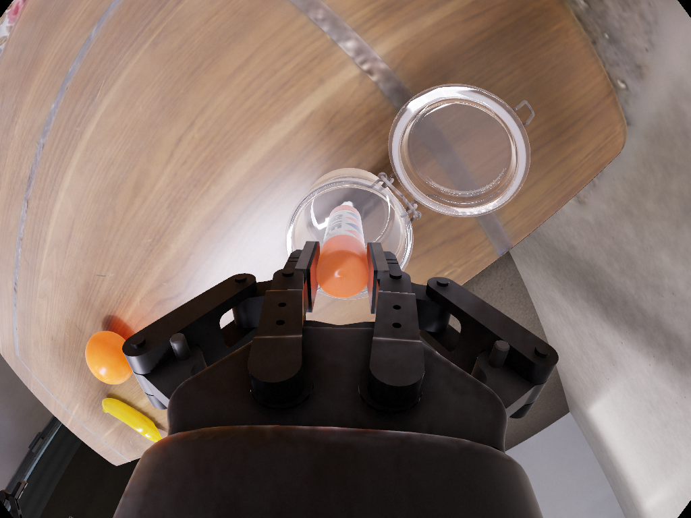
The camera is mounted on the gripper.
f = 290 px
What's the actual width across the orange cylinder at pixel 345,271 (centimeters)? 2.5 centimeters
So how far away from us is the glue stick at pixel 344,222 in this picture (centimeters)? 18.5 centimeters
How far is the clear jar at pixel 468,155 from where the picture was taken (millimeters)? 150 millimeters
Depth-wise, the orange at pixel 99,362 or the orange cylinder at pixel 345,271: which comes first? The orange cylinder
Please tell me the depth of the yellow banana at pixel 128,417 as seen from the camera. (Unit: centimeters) 36.9 centimeters
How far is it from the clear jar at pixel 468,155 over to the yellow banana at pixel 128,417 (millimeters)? 624 millimeters
